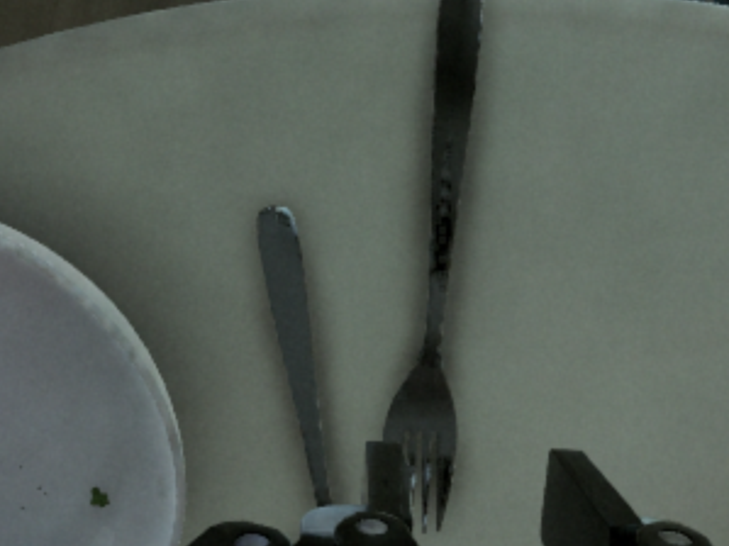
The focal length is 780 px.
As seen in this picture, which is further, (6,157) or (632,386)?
(632,386)

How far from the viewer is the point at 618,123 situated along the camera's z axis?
0.836ft

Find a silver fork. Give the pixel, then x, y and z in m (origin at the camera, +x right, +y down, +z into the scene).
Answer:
[459, 3], at (0.029, -0.082, 0.239)

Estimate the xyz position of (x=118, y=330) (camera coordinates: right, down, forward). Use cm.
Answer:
(-6.9, 1.6, 21.8)

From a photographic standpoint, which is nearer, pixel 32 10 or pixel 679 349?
pixel 679 349

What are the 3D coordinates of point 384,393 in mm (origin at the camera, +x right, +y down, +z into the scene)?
(7, 45, 287)

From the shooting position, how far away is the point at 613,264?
10.68 inches

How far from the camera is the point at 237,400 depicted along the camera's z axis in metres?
0.287

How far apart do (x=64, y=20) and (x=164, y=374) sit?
2.715 feet

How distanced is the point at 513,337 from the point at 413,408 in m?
0.045

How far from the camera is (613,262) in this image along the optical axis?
0.271 m

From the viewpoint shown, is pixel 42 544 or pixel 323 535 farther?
pixel 42 544

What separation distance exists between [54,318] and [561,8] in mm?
192

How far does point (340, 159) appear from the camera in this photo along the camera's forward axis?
10.12 inches

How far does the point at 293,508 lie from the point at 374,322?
8.5 cm

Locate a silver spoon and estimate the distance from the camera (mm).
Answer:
(296, 318), 270 mm

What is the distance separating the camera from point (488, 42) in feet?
0.805

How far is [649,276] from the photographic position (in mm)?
273

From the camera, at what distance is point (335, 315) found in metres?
0.276
